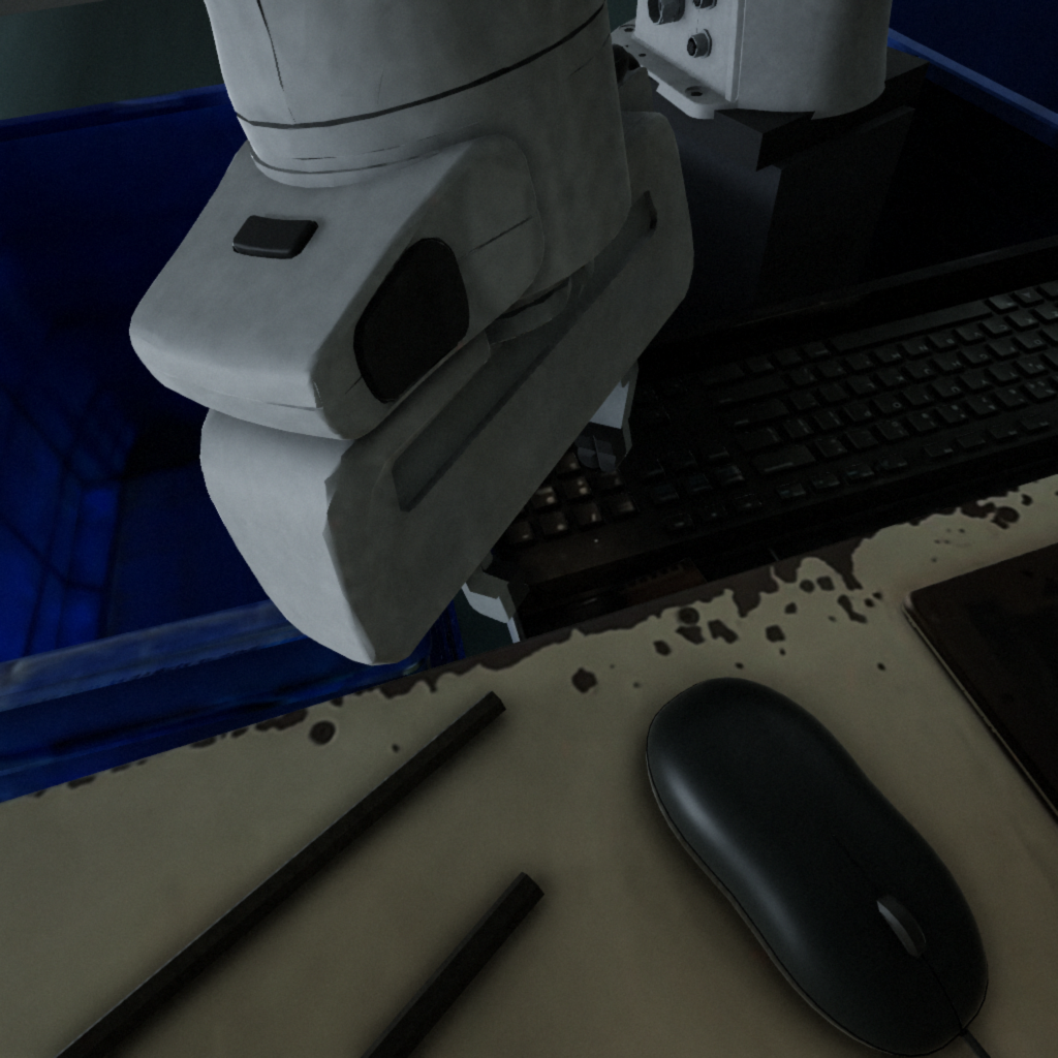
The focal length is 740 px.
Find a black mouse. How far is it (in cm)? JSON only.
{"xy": [829, 866], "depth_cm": 21.7}
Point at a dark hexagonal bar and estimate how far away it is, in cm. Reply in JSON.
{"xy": [459, 734], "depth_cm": 27.1}
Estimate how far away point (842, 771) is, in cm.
23.3
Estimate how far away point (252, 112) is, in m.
0.15
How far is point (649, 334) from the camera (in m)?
0.27
